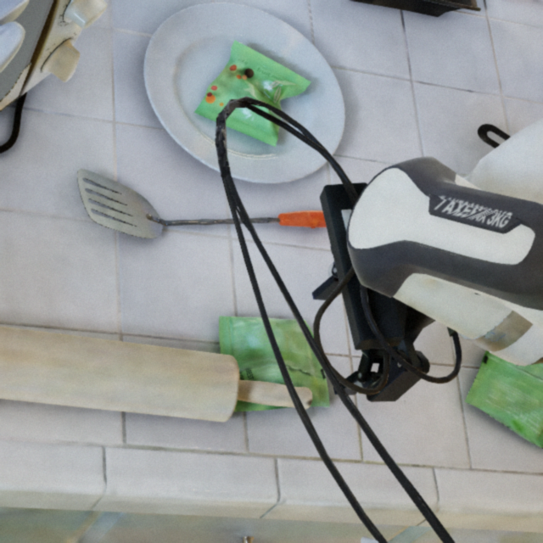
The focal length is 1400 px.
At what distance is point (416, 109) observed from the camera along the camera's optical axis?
4.902 feet

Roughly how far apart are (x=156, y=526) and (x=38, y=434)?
18.0 centimetres

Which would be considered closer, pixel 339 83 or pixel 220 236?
pixel 220 236

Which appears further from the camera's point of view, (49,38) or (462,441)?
(462,441)

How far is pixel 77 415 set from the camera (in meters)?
1.181

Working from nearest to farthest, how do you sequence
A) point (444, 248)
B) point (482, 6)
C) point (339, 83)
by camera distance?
point (444, 248)
point (339, 83)
point (482, 6)

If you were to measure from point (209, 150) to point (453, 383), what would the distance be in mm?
323

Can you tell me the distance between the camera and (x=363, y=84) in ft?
4.860

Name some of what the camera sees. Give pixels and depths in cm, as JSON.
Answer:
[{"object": "wooden rolling pin", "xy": [204, 397], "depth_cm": 117.8}, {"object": "spatula", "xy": [143, 217], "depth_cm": 128.4}]

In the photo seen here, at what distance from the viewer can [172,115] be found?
134.0 centimetres

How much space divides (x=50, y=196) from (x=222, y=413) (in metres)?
0.259

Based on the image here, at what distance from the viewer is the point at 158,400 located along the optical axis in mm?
1167

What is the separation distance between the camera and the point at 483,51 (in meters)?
1.574

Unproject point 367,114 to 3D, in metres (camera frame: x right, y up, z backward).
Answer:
(0.100, 0.164, -1.464)

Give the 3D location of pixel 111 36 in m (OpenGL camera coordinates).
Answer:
(-0.158, 0.231, -1.384)

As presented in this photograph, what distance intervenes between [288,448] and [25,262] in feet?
0.930

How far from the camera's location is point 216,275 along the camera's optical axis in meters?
1.300

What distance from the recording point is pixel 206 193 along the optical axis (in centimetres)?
133.9
